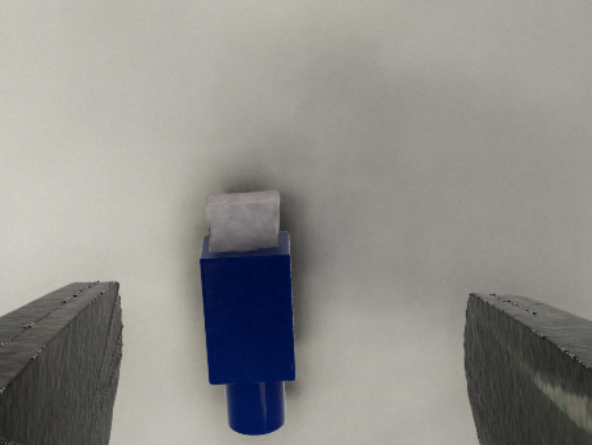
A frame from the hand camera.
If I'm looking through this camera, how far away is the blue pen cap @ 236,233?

6.0 inches

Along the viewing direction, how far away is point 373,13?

6.0 inches

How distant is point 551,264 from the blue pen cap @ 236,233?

2.1 inches

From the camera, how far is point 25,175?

6.2 inches

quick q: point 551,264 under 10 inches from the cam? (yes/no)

yes

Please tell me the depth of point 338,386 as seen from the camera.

6.7 inches

